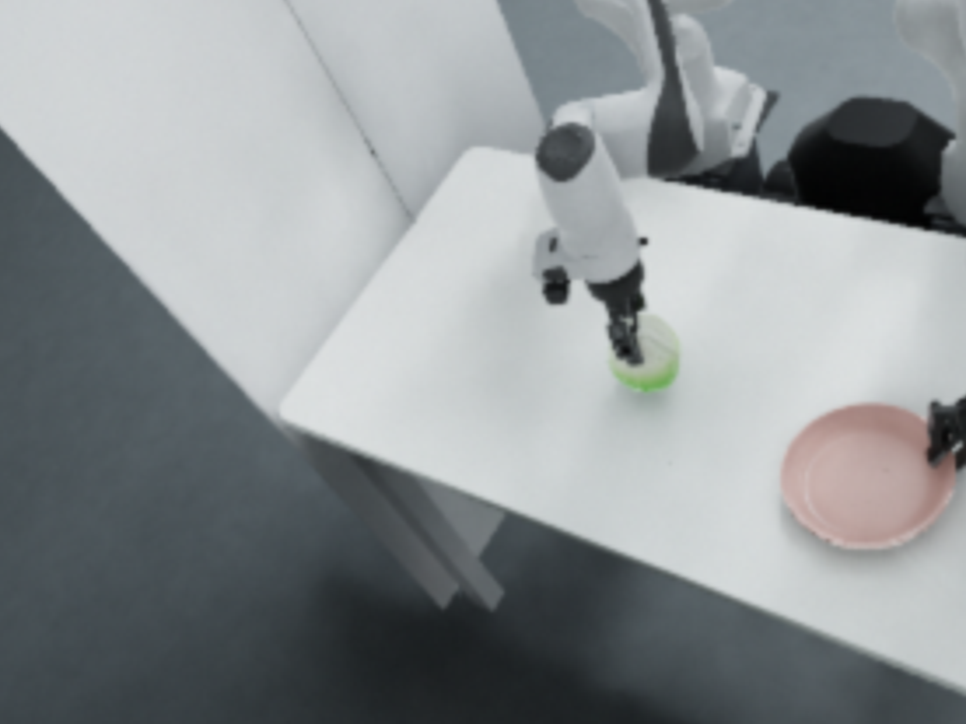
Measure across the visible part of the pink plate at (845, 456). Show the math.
True span: about 20.2 cm
Edge pixels: (781, 475), (955, 475)
Apparent span = 955 - 781 = 174 px
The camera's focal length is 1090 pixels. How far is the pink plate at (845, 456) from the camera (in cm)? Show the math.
Distance from the camera = focal length * true span / apparent span = 1090 * 20.2 / 174 = 126.5 cm
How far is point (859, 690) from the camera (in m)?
1.953
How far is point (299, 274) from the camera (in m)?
1.669
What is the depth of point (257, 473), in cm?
268.2
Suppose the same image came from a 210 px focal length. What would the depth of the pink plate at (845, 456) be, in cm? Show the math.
Distance from the camera = focal length * true span / apparent span = 210 * 20.2 / 174 = 24.4 cm
